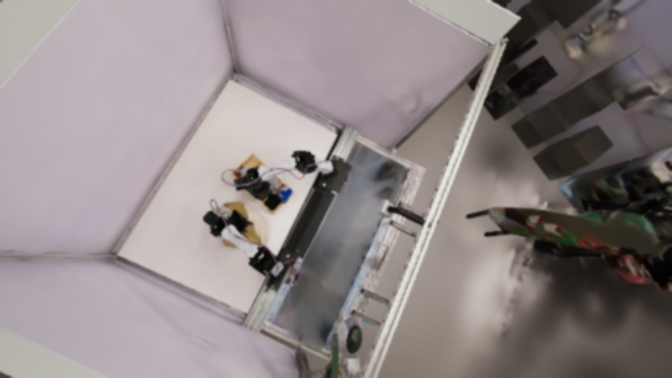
Does the spot at pixel (240, 57) or the spot at pixel (319, 45) sit farther from the camera? Answer: The spot at pixel (240, 57), by depth.
Where along the depth axis is the spot at pixel (274, 105), counting from the camera? Answer: 6.3 feet.
I need to know if the spot at pixel (298, 295) is closer than 2.3 feet to the camera. Answer: nope
When you look at this photo, can you tell me which of the two, the spot at pixel (137, 320) or the spot at pixel (243, 288), is positioned farther away from the camera that took it? Answer: The spot at pixel (243, 288) lies farther out.
depth of the spot at pixel (271, 369) Answer: It's roughly 4.1 feet from the lens.
What's the 3D distance the spot at pixel (298, 295) to the spot at pixel (240, 57)? Answer: ~4.4 feet
